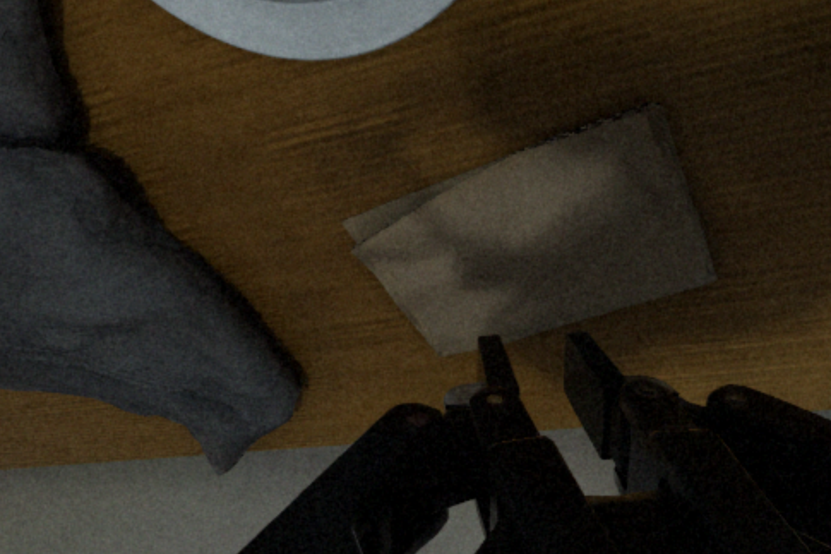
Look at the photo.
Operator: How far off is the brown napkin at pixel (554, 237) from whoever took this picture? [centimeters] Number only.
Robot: 26.2
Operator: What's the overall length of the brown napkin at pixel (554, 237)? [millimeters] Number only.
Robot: 160
